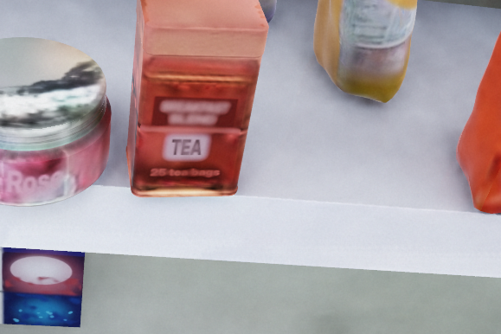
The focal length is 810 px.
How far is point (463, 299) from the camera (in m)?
0.695
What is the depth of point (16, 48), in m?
0.328
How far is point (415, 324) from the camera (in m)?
0.713
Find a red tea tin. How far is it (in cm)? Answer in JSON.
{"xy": [183, 33], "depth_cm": 28.0}
